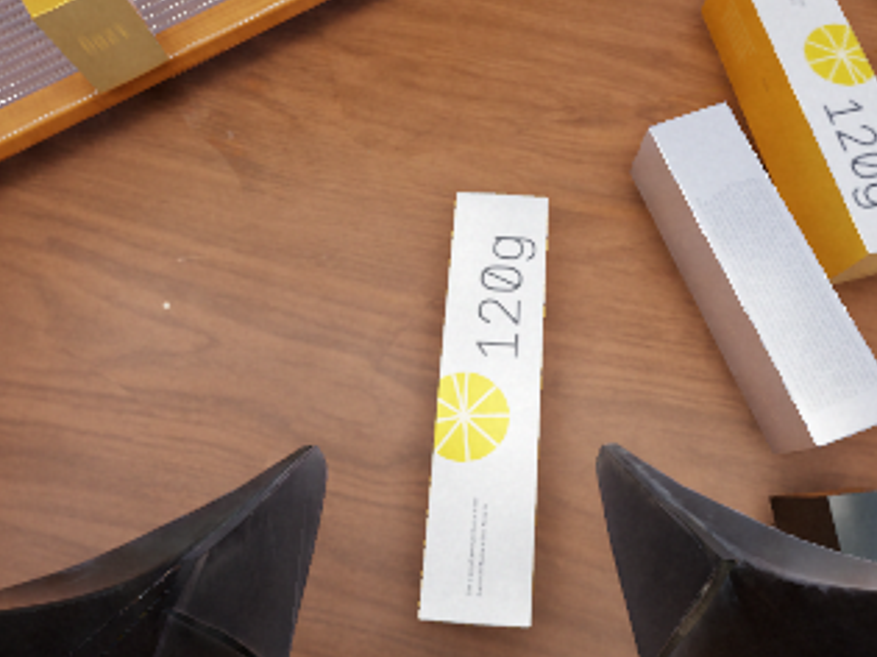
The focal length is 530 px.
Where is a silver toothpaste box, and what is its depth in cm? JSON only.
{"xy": [814, 396], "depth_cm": 22.6}
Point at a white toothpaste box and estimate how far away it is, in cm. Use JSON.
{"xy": [496, 377], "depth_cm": 22.6}
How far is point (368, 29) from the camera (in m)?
0.319
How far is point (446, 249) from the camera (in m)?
0.283
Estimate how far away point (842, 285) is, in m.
0.279
